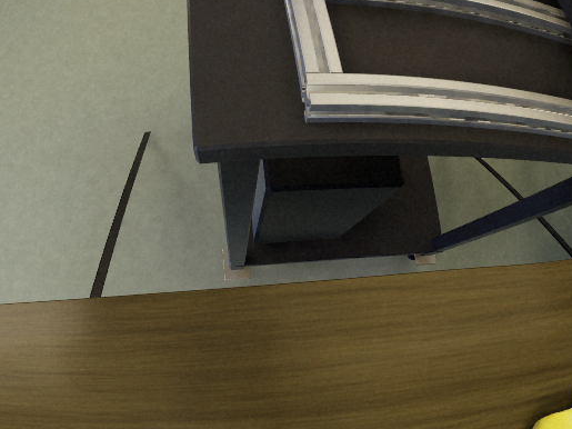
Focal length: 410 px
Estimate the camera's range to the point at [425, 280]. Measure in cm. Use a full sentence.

The point at [425, 280] appears at a camera distance of 20.4 centimeters.

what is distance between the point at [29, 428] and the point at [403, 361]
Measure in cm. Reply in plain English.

Straight-line distance, the point at [29, 428] to the point at [403, 361]: 19.9 centimeters.

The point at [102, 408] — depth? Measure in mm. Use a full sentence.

The distance between the lens and the point at [102, 408] is 167 millimeters.

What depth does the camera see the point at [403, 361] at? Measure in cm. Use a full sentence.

In this image, the depth of the point at [403, 361] is roughly 19.2 centimeters.

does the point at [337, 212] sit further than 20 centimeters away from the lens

Yes

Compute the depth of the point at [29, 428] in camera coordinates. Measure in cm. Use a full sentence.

Looking through the camera, the point at [29, 428] is about 15.8 centimeters away.

